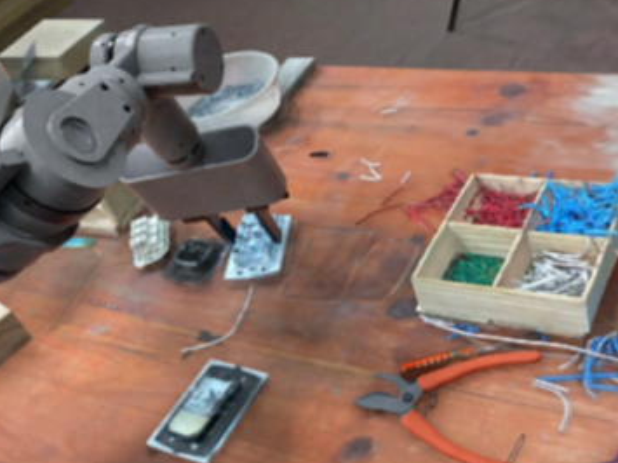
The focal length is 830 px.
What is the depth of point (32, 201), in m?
0.486
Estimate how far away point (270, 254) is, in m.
1.027
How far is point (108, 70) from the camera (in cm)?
67.9
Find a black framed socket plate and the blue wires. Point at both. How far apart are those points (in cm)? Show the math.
Black framed socket plate: at (213, 418), depth ≈ 86.3 cm
Blue wires: at (563, 223), depth ≈ 92.8 cm
Offset across the image ≈ 43.0 cm
Depth offset = 92.8 - 86.3 = 6.5 cm
Distance = √(offset across the image² + depth offset²) = √(43.0² + 6.5²) = 43.5 cm
